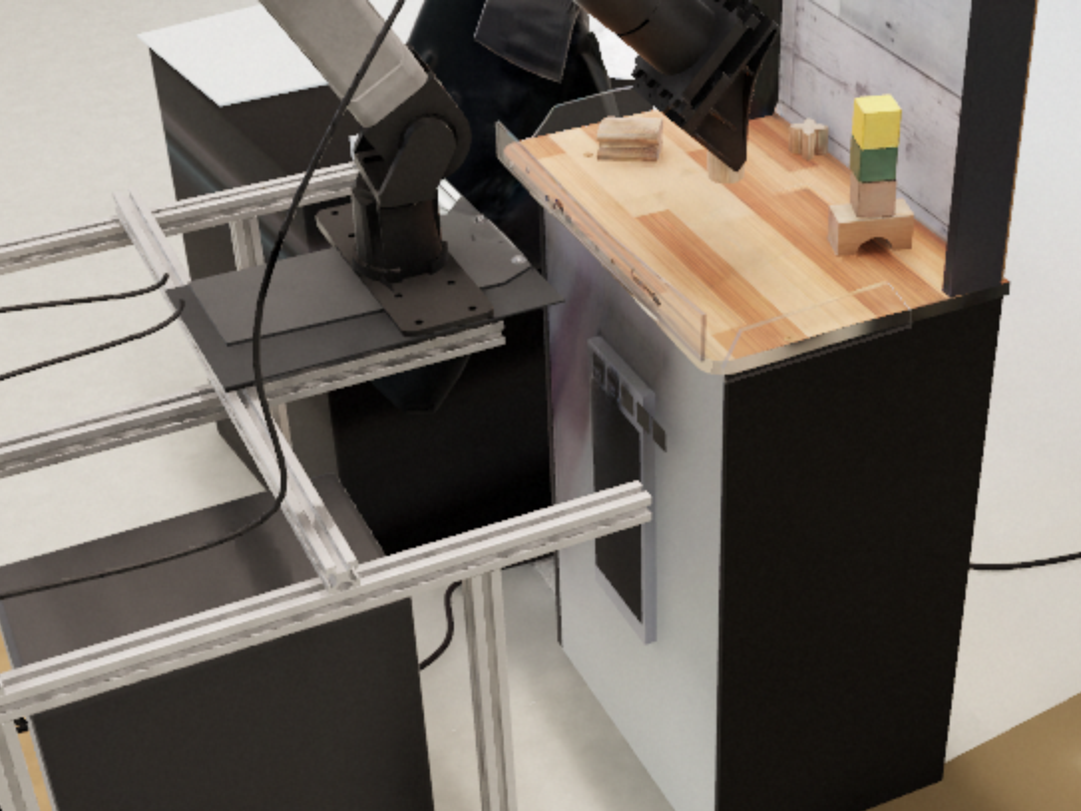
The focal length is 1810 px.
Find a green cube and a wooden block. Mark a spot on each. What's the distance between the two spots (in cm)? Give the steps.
Green cube: pixel (880, 160), depth ~ 136.6 cm
Wooden block: pixel (851, 234), depth ~ 139.6 cm
Gap in the image plane ~ 5.5 cm
Depth gap = 139.6 - 136.6 = 3.0 cm
Distance = sqrt(gap in the image plane**2 + depth gap**2) = sqrt(5.5**2 + 3.0**2) = 6.3 cm
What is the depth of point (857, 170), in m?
1.375
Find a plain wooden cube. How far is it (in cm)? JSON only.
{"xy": [866, 192], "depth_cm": 138.1}
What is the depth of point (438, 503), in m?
1.920
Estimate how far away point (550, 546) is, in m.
1.138
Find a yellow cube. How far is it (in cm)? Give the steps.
Location: (878, 114)
Edges: (876, 95), (876, 149)
Apparent span = 149 - 95 = 54 px
Actual span ~ 4.0 cm
Depth = focal length * actual span / apparent span = 1810 * 4.0 / 54 = 134.1 cm
